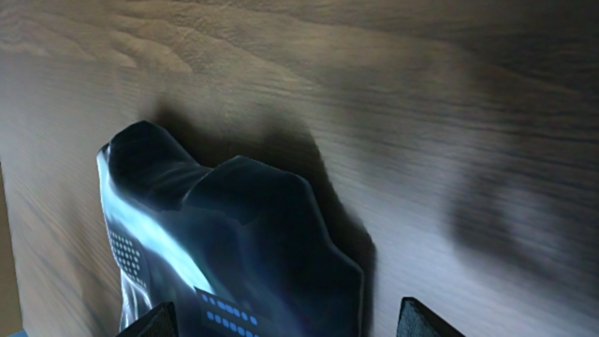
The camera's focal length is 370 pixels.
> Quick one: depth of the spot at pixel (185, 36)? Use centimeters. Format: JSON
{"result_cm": 18.3}
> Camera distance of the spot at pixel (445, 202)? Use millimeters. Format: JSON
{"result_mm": 107}
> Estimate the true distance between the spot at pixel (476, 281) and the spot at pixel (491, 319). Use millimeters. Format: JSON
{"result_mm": 11}
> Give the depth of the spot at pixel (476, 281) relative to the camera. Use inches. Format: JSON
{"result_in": 4.1}
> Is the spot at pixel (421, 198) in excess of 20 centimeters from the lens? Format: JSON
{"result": false}
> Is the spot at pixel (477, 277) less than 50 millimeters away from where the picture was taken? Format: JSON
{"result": false}
